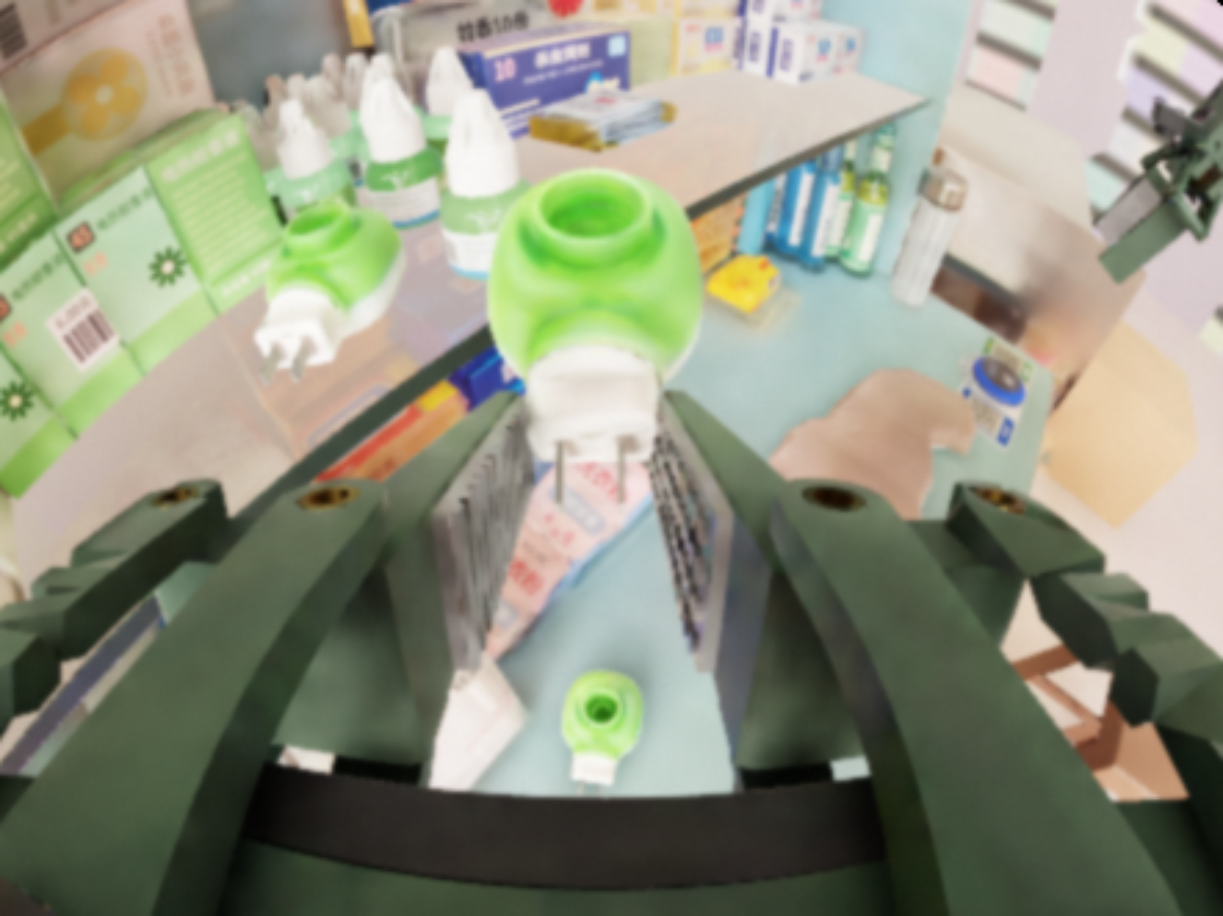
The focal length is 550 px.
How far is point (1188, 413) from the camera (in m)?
0.814
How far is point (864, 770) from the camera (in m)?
0.339
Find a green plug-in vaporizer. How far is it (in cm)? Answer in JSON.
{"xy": [607, 330], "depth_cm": 10.8}
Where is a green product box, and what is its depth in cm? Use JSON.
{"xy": [12, 363], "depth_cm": 13.2}
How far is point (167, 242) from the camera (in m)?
0.171
